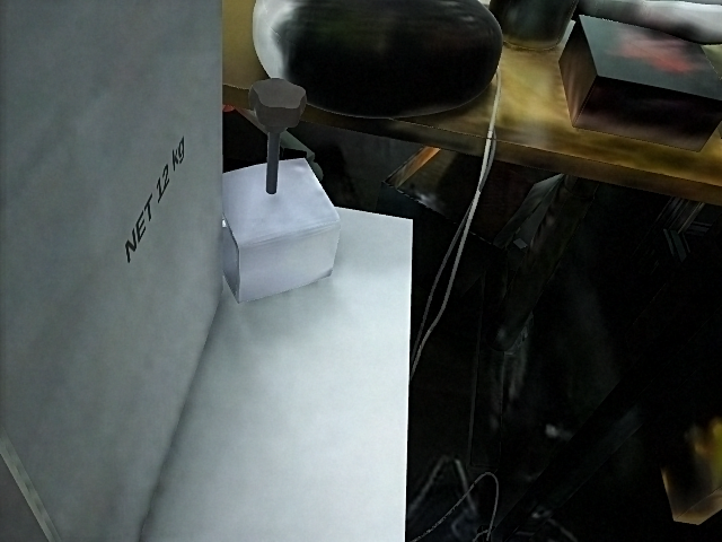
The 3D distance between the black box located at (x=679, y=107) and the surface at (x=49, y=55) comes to 506mm.
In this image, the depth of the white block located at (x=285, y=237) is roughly 435mm.
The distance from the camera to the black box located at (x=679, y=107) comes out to 522mm.
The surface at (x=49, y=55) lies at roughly 155mm from the camera.
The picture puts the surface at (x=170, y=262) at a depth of 307mm.
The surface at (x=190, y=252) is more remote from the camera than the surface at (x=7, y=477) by 160mm.
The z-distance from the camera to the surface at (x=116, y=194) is 218mm.
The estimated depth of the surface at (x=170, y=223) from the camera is 294mm.
